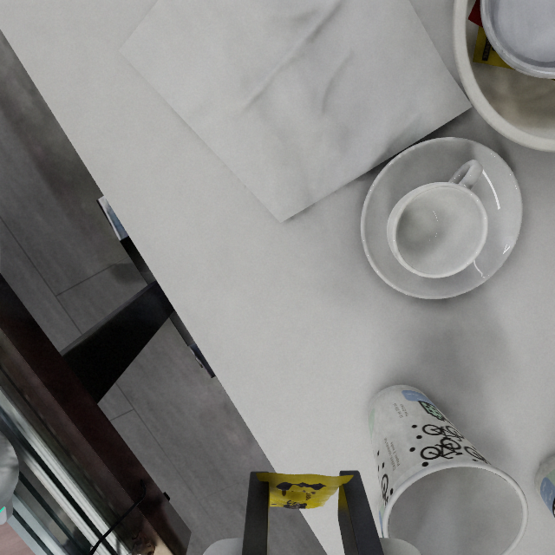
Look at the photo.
What depth does the camera see the white napkin located at (x=255, y=97) at? Round it. Reply in plain English.
Around 27 cm.
What depth does the camera see the point at (x=82, y=433) at? Round it. Reply in plain English.
Around 49 cm.
What depth does the camera see the small white mug located at (x=455, y=223) at? Round it. Reply in plain English.
Around 27 cm.
What depth does the camera see the yellow packet located at (x=316, y=496) at? Round it. Reply in plain English.
Around 15 cm.
What depth does the camera see the paper cup located at (x=440, y=517) at? Round it. Reply in plain English.
Around 28 cm.
